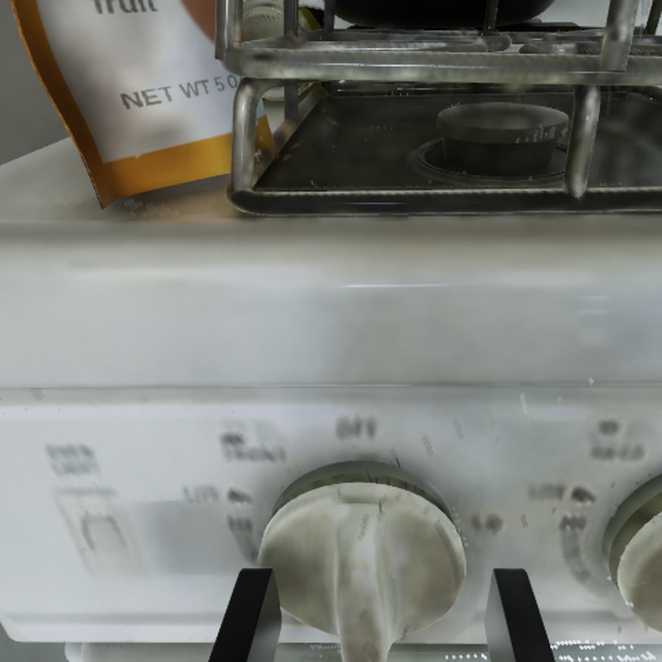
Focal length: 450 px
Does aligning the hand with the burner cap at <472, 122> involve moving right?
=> Yes
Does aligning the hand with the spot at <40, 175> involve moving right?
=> No
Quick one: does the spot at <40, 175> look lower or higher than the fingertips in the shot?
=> Higher
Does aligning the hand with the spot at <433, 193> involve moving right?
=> Yes
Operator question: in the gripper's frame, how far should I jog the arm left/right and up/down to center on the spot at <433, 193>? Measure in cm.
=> Right by 1.5 cm; up by 8.0 cm
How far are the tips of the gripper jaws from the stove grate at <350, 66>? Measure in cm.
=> 13.0 cm
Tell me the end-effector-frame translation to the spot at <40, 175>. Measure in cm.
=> Left by 10.5 cm; up by 8.4 cm; forward by 7.3 cm
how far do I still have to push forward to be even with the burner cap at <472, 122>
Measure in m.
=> 0.151 m
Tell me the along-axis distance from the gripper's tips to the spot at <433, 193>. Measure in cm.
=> 6.7 cm
